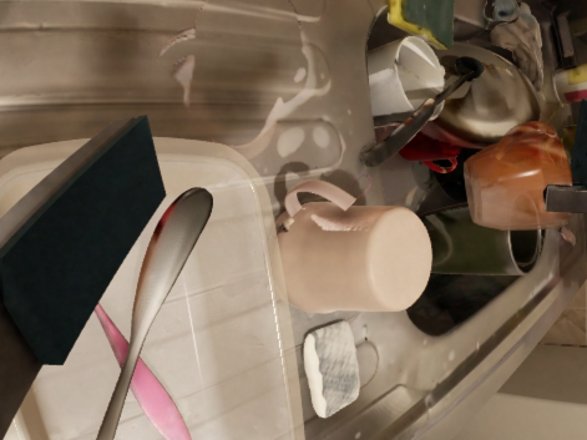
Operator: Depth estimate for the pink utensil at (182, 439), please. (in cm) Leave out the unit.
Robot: 25.7
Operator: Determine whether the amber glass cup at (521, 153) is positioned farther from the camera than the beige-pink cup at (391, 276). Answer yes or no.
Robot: Yes
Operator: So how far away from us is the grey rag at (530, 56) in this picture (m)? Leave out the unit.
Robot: 0.544
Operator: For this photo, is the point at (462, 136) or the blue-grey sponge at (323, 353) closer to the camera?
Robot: blue-grey sponge at (323, 353)
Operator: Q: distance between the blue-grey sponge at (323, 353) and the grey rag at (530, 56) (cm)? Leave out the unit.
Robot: 50.2
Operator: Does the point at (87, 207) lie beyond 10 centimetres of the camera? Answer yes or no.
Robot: No
